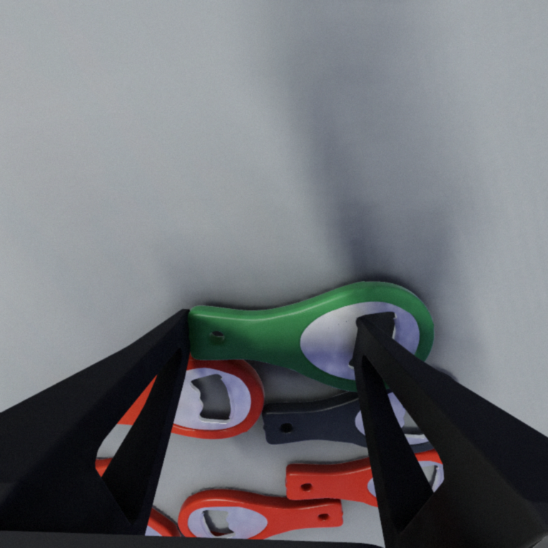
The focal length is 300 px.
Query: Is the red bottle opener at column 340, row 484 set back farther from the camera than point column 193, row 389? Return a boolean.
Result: true
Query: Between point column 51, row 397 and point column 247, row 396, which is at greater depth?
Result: point column 247, row 396
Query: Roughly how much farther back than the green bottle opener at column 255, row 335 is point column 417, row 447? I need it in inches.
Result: about 1.2in
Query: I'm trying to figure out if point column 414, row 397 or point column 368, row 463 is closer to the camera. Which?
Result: point column 414, row 397
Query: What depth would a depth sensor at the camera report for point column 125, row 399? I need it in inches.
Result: about 2.7in
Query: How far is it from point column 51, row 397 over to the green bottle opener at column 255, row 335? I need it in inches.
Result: about 2.6in
